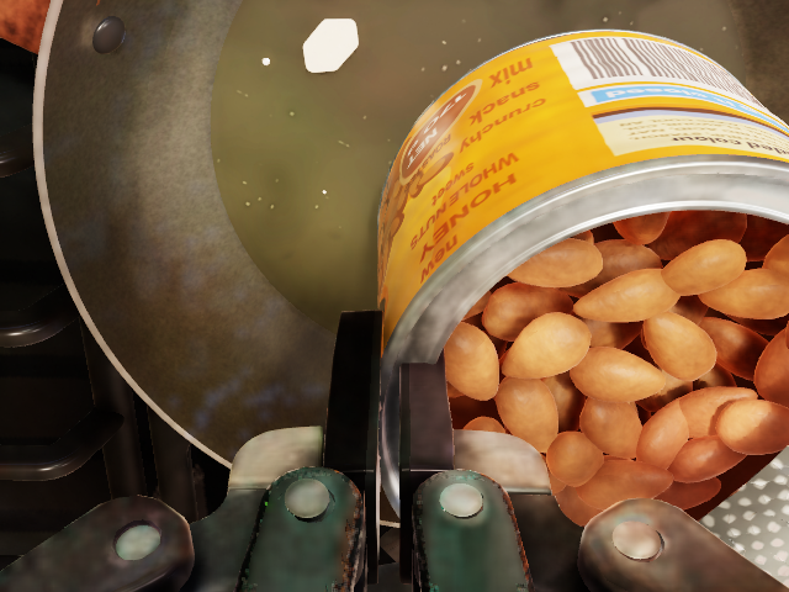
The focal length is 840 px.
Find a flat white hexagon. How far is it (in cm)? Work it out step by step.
Location: (318, 49)
Edges: (303, 45), (358, 45)
Apparent span = 358 - 303 = 55 px
True span ~ 1.4 cm
Distance = focal length * true span / apparent span = 840 * 1.4 / 55 = 21.4 cm
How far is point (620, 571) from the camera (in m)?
0.088
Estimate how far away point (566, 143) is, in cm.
11.8
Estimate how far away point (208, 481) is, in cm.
38.1
